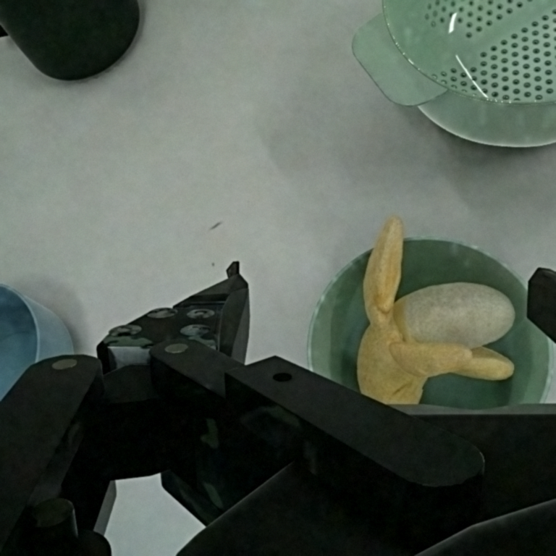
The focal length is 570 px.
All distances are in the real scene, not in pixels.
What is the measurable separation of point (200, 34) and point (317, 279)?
0.269 metres

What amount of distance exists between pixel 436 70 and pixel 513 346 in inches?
8.77

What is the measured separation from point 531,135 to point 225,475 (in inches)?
13.57

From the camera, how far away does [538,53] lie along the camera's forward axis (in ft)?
1.442

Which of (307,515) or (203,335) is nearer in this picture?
(307,515)

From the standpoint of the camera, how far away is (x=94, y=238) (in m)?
0.487

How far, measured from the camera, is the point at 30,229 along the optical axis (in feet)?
1.661

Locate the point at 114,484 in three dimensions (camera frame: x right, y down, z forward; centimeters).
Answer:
(-3.1, 3.9, 10.7)

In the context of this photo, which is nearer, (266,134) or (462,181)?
(462,181)

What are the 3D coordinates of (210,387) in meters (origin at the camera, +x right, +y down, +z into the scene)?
(-0.011, 0.017, 0.090)

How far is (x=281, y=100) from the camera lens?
19.18 inches

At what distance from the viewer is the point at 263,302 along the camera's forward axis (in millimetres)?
433

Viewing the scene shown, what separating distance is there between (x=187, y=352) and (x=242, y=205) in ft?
1.202

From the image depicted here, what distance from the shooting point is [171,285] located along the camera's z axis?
456mm

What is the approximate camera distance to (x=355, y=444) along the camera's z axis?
0.063 meters

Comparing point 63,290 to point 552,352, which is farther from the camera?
point 63,290

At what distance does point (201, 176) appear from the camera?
48.2 cm
